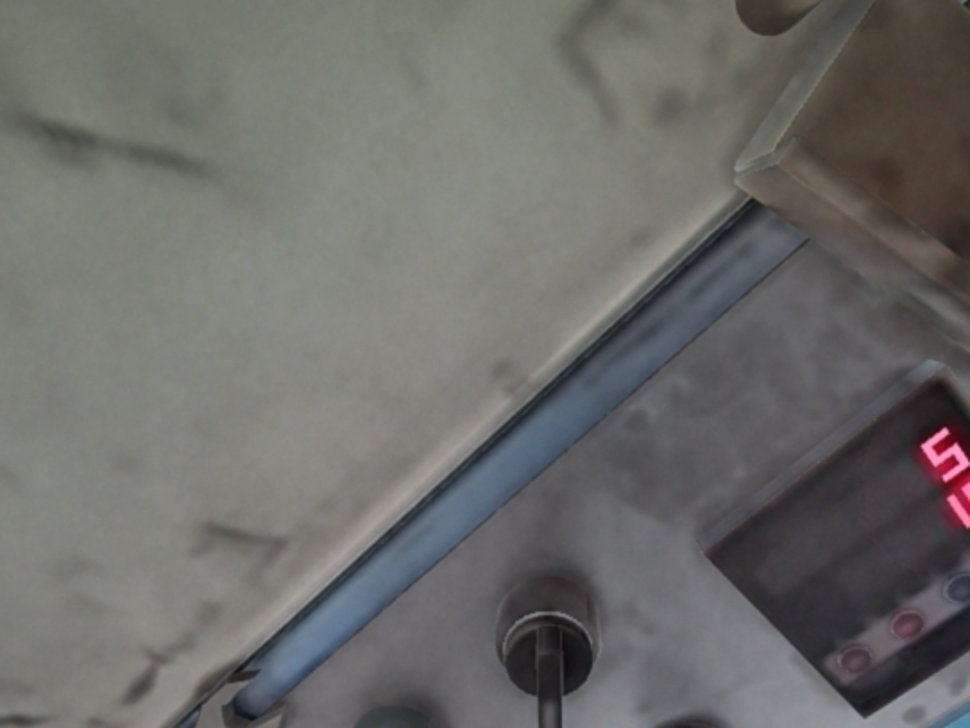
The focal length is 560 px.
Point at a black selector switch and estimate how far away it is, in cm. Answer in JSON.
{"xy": [559, 655], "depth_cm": 13.3}
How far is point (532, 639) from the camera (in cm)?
14.4
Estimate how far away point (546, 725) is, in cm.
13.8
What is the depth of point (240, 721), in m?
0.172
